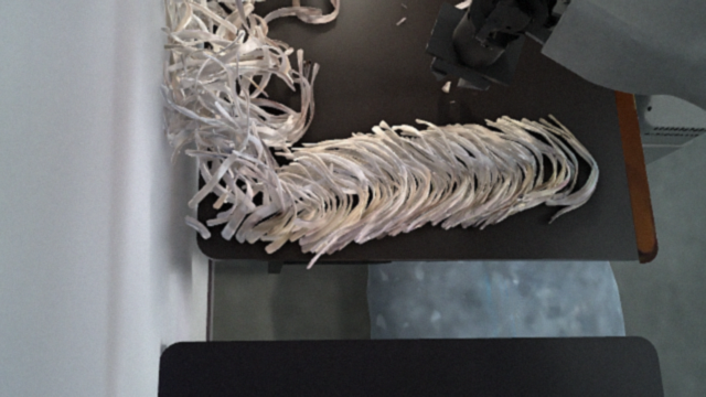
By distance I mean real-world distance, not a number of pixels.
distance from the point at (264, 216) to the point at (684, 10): 45.7 centimetres.
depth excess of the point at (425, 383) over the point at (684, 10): 18.3 centimetres.
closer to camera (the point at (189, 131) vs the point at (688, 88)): The point at (688, 88).
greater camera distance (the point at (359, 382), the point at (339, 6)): The point at (339, 6).
